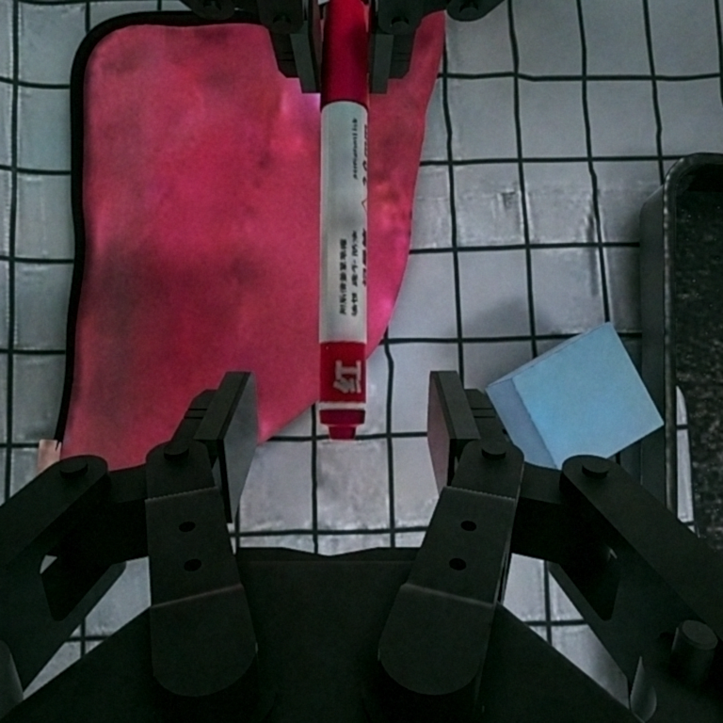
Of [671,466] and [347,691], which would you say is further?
[671,466]

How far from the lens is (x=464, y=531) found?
9.9 cm

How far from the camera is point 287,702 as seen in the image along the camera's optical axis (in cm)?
7.9

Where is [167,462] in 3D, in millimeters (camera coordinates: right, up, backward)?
(-38, -20, -125)

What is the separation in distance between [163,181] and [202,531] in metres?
0.252

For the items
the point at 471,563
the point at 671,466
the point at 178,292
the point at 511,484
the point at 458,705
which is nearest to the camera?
the point at 458,705

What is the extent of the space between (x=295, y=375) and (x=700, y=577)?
242 millimetres

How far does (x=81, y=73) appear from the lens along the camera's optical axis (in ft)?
1.099

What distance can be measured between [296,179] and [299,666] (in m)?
0.282

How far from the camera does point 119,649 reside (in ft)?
0.282

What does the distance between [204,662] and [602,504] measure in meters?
0.073

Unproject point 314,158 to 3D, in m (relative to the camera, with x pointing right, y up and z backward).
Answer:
(-0.024, 0.105, -0.333)

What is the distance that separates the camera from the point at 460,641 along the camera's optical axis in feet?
0.252

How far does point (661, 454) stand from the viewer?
0.989 feet

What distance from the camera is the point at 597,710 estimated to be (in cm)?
7.8

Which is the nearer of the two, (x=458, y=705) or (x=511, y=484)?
(x=458, y=705)

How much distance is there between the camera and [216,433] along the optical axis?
0.137 m
